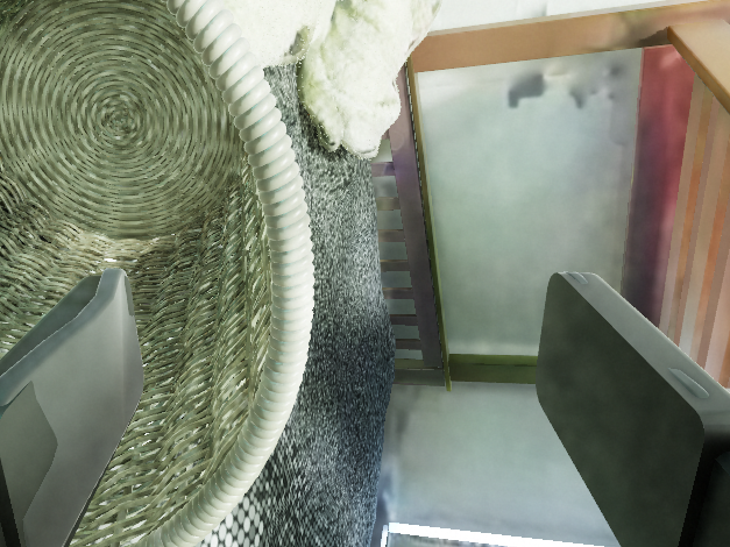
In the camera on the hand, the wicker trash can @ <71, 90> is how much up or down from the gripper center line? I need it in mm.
up 6 millimeters
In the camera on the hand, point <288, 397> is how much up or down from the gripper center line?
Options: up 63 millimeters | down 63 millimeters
down 63 millimeters
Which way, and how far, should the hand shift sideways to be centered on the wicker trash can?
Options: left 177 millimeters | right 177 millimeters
left 177 millimeters
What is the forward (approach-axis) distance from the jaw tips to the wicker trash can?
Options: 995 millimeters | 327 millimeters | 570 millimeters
327 millimeters
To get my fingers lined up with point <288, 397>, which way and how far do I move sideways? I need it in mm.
left 13 millimeters
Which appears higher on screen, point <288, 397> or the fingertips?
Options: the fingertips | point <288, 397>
the fingertips
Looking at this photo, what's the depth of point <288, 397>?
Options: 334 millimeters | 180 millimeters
180 millimeters
